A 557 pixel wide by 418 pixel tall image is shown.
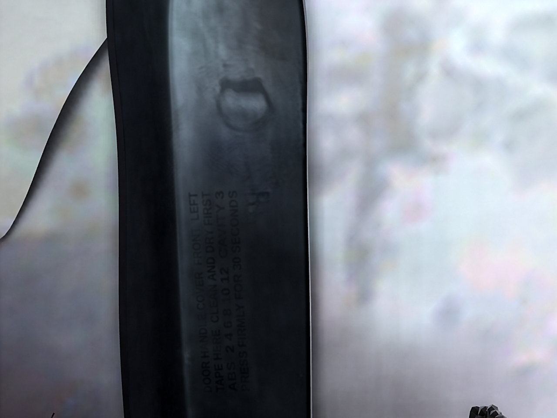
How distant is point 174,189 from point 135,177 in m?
0.011

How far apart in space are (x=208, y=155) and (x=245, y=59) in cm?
2.0

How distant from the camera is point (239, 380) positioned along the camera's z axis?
124 millimetres

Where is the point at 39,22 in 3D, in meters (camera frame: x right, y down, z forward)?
(-0.045, -0.035, 0.107)

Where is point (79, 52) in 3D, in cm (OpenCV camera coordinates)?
(-3.8, -3.0, 10.8)

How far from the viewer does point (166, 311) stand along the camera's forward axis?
118 millimetres

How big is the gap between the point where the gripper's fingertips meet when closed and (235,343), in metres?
0.031

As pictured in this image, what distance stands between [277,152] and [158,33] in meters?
0.032

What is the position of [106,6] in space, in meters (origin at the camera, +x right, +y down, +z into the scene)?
(-0.030, -0.036, 0.101)

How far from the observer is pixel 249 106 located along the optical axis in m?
0.113

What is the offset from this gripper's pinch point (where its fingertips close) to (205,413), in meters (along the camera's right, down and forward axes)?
(-0.014, 0.005, 0.030)

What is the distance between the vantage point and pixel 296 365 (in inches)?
4.78

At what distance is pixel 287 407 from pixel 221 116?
63 millimetres

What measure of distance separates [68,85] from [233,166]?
0.114ft

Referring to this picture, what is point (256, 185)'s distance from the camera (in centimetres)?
11.7

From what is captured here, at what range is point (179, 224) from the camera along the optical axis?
118mm

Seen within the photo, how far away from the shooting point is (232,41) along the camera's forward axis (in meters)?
0.111

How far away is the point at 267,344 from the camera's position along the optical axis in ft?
0.400

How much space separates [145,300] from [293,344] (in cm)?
3.3

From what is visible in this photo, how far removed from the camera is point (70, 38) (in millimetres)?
108
